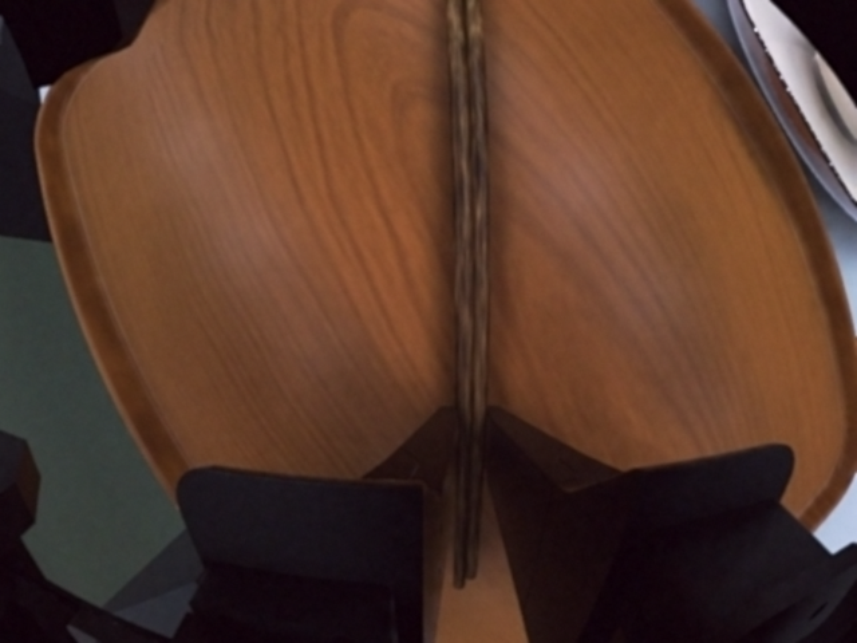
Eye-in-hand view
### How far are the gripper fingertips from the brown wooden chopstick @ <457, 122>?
84 mm

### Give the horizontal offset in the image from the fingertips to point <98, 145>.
146 mm left

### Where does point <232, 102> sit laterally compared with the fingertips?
78 mm left

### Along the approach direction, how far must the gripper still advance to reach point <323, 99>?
25 mm

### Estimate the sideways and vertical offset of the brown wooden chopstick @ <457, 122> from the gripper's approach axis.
3 mm left / 83 mm up

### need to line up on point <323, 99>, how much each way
44 mm left / 97 mm up

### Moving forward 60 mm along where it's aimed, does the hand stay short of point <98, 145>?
nope

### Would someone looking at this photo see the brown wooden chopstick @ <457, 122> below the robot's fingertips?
nope

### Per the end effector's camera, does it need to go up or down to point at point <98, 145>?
up

